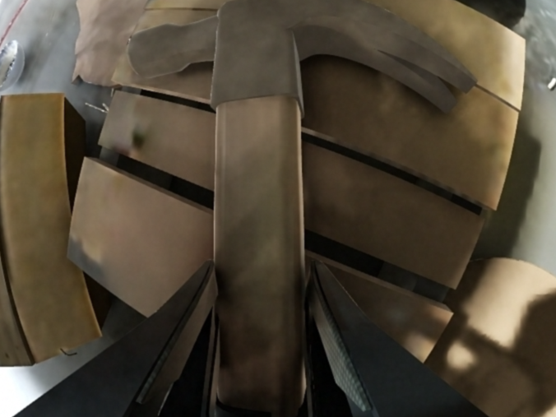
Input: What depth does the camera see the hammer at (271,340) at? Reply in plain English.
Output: It's roughly 7.8cm from the lens.
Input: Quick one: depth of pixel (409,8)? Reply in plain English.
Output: The camera is 9.8cm from pixel (409,8).
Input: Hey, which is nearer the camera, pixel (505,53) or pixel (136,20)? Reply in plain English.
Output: Pixel (505,53) is the nearer one.
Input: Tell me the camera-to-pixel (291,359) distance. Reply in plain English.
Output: 7.7cm, roughly.
